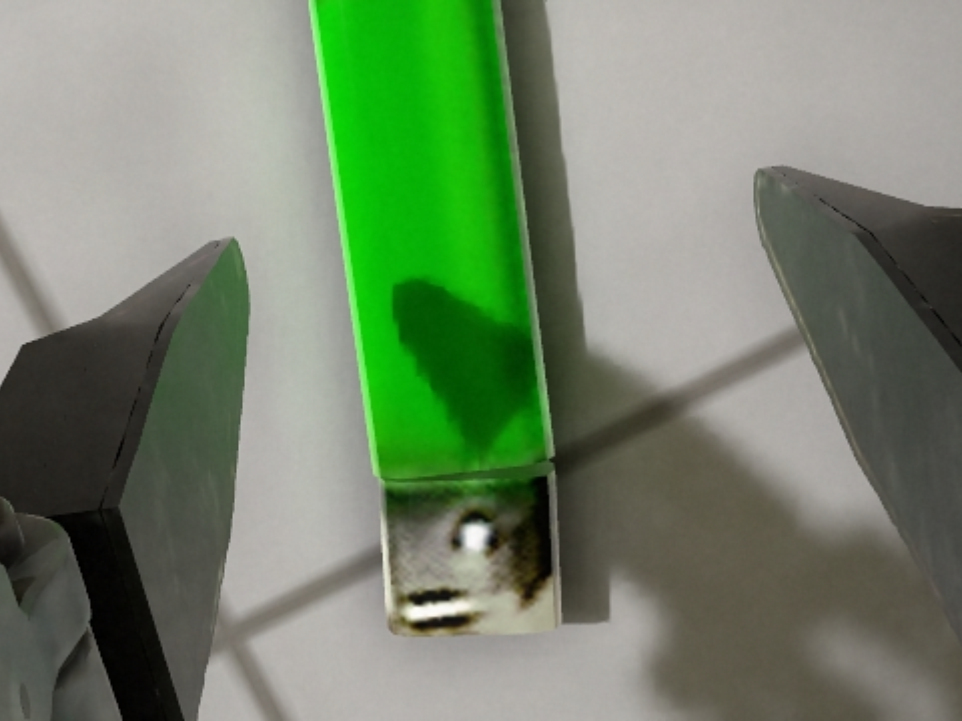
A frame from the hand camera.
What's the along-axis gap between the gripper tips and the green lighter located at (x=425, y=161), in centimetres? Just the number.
2.4
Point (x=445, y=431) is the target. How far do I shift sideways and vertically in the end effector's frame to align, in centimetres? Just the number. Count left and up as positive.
[0.5, -3.2]
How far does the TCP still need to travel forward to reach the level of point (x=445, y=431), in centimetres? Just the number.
1.3
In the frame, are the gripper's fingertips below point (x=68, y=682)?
no
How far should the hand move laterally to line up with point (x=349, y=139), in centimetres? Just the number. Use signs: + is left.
1.6
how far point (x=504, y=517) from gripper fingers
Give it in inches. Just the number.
1.7
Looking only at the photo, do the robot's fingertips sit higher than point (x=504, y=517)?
yes
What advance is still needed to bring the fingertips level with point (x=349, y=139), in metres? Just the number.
0.026
